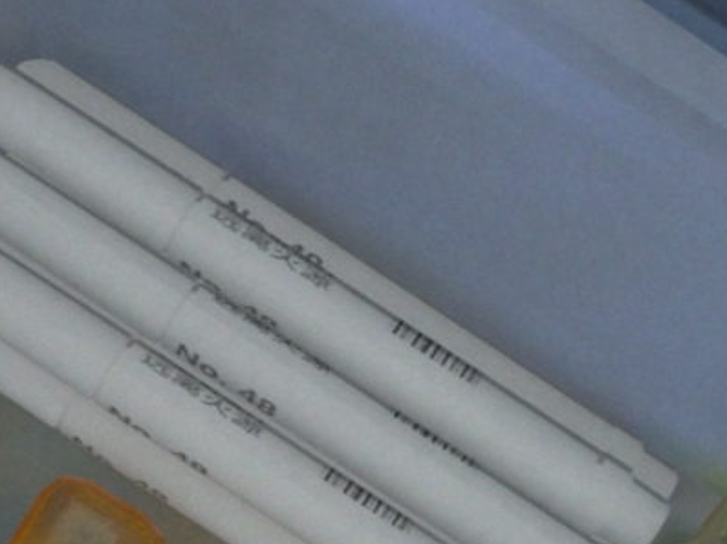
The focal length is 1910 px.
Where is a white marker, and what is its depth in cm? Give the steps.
Pixel: (389, 458)
Edge pixels: (378, 490), (421, 425)
Apparent span = sqrt((421 - 378)**2 + (490 - 425)**2) = 78 px
Physical span ~ 1.3 cm
Depth = focal length * physical span / apparent span = 1910 * 1.3 / 78 = 31.8 cm
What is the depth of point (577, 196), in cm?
27.1
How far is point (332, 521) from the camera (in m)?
0.319
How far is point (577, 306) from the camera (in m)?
0.304
